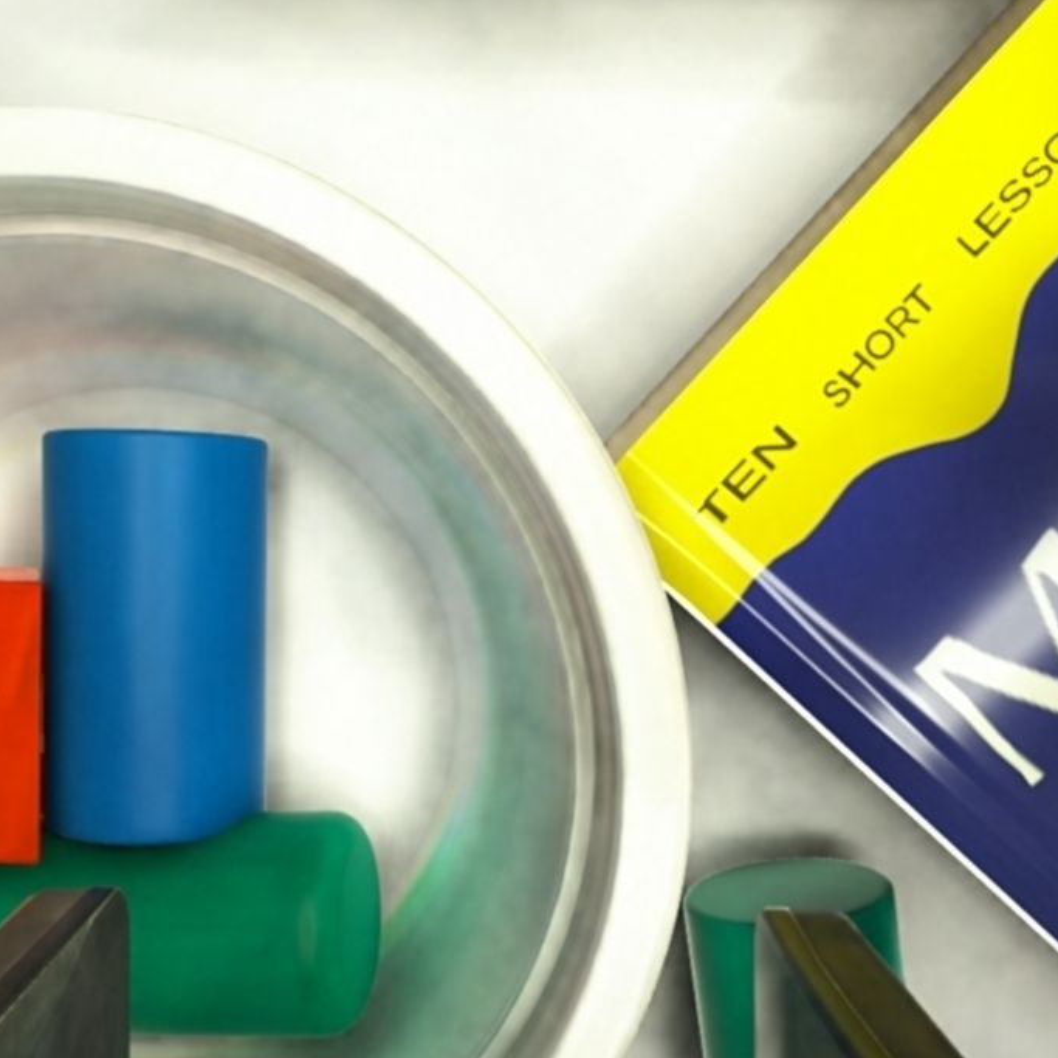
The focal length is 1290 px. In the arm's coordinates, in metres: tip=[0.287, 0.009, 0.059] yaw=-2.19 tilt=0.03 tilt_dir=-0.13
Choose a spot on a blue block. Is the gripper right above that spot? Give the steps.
Blue block: pixel (124, 563)
Going straight down, the gripper lands at: (463, 736)
Offset right in the image ~ -0.045 m
Offset up in the image ~ 0.029 m
Image right, in the arm's axes = (cos(yaw), sin(yaw)) = (cos(-2.19), sin(-2.19)) = (-0.580, -0.814)
Image up, in the arm's axes = (-sin(yaw), cos(yaw)) = (0.814, -0.580)
Move = offset right * image right + offset up * image up = -0.045 * (-0.580, -0.814) + 0.029 * (0.814, -0.580) = (0.050, 0.020) m
Target = tip + move = (0.287, 0.009) + (0.050, 0.020) = (0.337, 0.029) m
Length of the move = sqrt(0.050**2 + 0.020**2) = 0.054 m
Lined up (within 0.02 m)? 0.054 >= 0.02, so no
